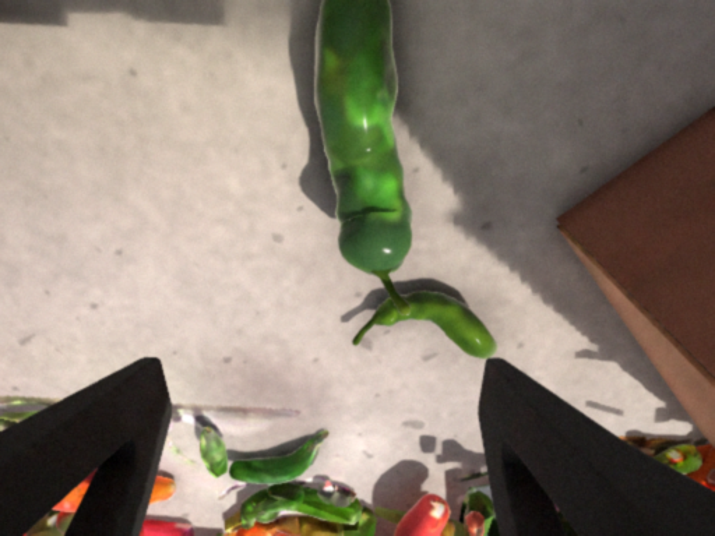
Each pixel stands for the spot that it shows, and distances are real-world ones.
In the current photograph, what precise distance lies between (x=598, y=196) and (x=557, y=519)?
18.4cm

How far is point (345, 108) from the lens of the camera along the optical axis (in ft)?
0.581

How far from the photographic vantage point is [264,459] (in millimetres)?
313

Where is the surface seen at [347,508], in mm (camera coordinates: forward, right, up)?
(323, -7, -163)

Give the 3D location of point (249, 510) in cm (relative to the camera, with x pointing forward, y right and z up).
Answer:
(32.4, -7.4, -16.5)

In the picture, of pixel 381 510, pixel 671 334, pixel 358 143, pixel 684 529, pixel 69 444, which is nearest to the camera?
pixel 684 529

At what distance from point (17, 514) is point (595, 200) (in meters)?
0.231

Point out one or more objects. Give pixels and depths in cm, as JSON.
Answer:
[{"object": "green pepper", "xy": [363, 134], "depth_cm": 18.2}]

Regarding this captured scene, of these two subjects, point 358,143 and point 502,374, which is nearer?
point 502,374

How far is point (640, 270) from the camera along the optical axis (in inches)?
6.82

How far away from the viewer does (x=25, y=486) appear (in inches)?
2.12

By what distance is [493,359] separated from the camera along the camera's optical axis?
0.085m

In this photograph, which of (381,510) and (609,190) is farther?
(381,510)

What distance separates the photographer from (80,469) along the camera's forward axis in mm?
64

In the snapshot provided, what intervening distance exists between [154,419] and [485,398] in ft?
0.198

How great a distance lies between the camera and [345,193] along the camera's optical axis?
7.71 inches

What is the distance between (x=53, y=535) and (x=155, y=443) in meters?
0.337

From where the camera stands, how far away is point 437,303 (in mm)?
240
